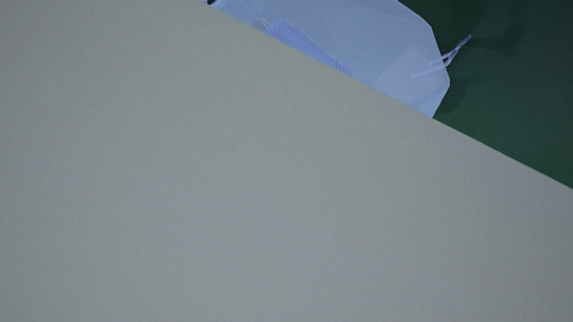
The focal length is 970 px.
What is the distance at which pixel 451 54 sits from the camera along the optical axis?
0.915 metres
